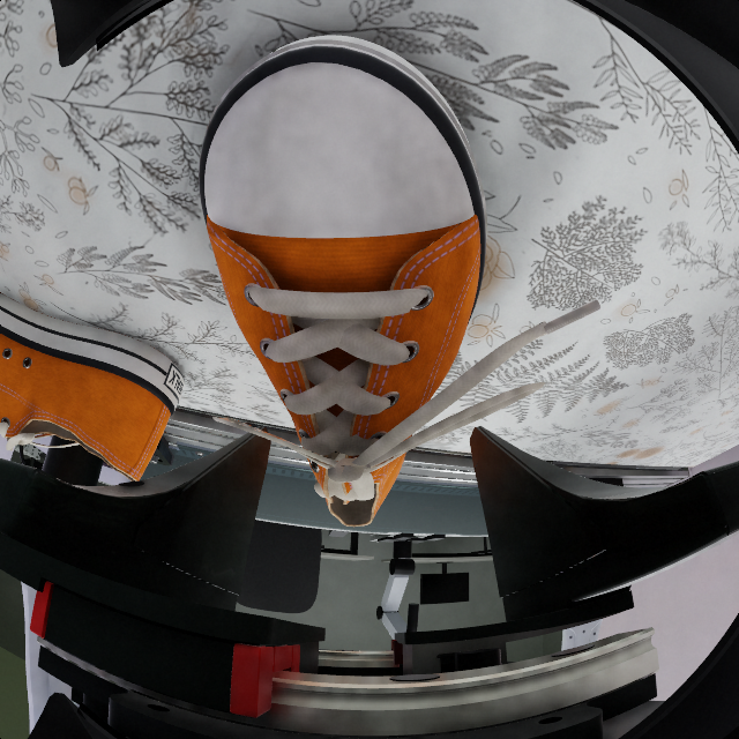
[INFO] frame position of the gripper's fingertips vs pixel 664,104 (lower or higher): Lower.
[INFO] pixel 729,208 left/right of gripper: Right.
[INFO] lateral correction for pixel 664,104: Right.
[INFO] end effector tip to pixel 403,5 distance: 14.3 cm.
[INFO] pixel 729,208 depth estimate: 8.5 cm.
